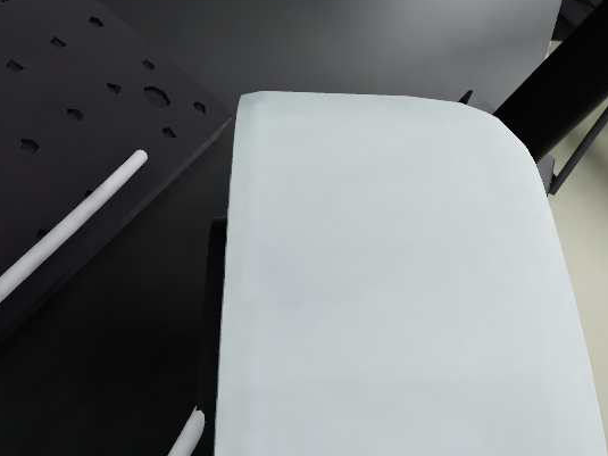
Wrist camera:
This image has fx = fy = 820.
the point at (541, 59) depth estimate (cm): 63.5
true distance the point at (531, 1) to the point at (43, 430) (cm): 62.1
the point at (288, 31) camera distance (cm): 43.2
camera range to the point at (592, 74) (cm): 36.3
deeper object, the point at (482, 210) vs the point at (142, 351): point at (142, 351)
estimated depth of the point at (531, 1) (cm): 71.7
